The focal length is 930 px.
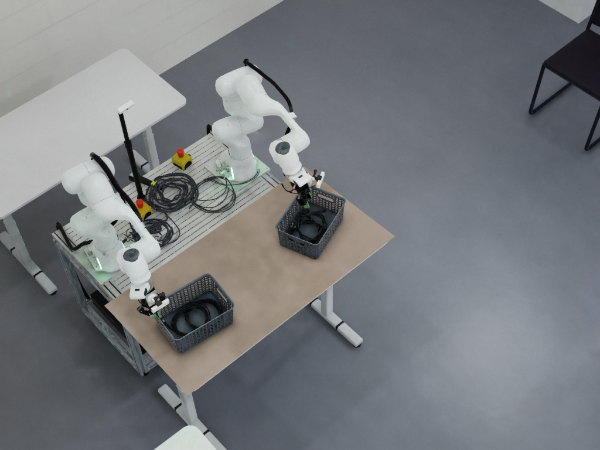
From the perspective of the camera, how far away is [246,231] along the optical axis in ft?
14.34

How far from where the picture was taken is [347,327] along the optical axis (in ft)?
16.49

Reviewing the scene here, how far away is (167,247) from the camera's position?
450.0cm

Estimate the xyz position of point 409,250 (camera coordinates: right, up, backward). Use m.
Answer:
(0.634, -0.148, -5.389)

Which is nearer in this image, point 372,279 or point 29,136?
point 29,136

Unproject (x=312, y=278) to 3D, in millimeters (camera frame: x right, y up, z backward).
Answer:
(57, -242, -4196)

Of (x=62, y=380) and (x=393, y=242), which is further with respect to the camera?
(x=393, y=242)

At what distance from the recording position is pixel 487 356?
4950 millimetres

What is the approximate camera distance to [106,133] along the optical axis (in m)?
4.89

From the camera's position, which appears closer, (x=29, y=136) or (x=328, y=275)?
(x=328, y=275)

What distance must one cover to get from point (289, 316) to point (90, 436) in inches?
54.21

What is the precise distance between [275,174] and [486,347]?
169.4cm

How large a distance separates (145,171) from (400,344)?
194.8 centimetres

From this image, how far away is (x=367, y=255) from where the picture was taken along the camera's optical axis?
4.27 meters

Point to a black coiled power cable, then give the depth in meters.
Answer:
[295,222], 4.321 meters

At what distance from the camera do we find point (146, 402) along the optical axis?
4829 millimetres

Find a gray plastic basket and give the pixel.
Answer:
[186,343]

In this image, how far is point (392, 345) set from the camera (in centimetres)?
500.5

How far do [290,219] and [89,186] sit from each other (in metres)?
0.99
